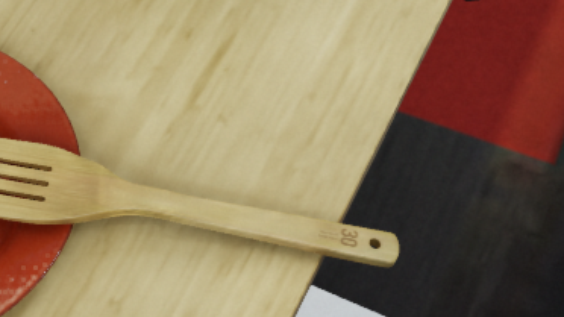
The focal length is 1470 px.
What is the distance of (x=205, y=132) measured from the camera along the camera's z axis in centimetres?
102.1

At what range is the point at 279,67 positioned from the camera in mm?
1057

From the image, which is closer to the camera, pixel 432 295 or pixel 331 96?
pixel 331 96

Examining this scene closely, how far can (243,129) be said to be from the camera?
1025 mm

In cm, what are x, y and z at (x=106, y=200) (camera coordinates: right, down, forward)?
(-11.3, 2.7, 94.8)

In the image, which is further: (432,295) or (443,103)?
(443,103)

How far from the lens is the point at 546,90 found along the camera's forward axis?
205.7 centimetres

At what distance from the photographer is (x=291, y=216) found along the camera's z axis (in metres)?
0.97

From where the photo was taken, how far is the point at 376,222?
1921 millimetres

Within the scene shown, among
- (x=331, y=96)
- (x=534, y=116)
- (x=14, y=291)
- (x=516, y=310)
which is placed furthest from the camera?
(x=534, y=116)

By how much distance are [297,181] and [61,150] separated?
0.16 metres

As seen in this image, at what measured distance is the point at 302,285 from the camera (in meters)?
0.96

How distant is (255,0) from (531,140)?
988 mm

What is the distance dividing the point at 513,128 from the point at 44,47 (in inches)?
42.51

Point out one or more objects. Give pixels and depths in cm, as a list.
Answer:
- wooden spatula (93,193): 94.9 cm

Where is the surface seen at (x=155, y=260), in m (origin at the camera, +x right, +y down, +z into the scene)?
(-0.083, 0.066, 0.961)

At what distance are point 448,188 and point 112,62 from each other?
0.97 m

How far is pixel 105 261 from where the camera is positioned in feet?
3.14
